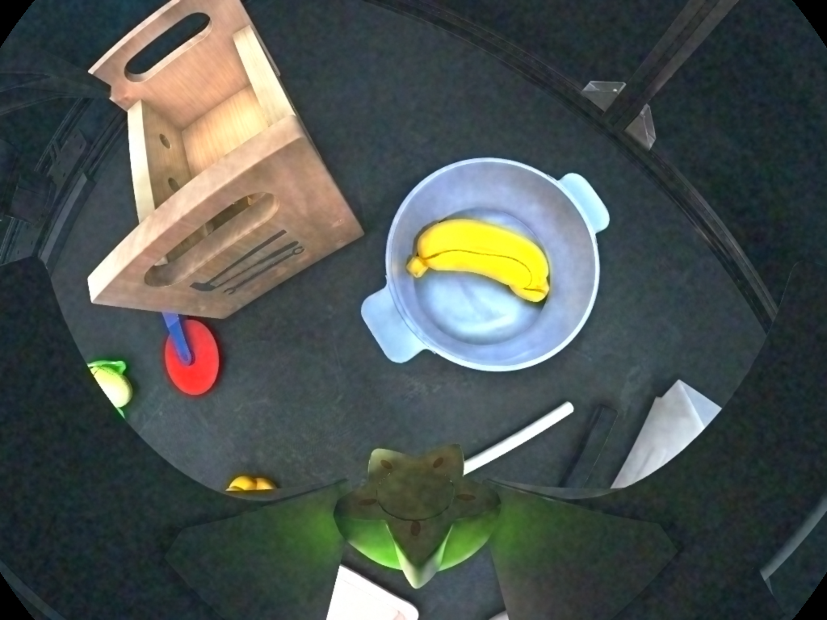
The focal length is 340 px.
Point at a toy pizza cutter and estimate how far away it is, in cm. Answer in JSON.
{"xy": [195, 350], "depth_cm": 22.2}
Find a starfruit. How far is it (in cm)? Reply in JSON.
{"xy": [401, 516], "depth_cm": 7.9}
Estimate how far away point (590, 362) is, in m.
0.220
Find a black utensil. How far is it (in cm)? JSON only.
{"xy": [591, 451], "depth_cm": 20.4}
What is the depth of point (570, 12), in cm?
16.3
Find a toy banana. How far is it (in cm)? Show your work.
Position in the image: (479, 241)
Edges: (417, 242), (548, 269)
Size in the image = √((548 - 417)² + (269 - 242)²) = 134 px
Actual size ≈ 8.1 cm
Distance from the camera = focal length × actual size / size in the image = 340 × 8.1 / 134 = 20.6 cm
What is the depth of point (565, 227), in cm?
19.4
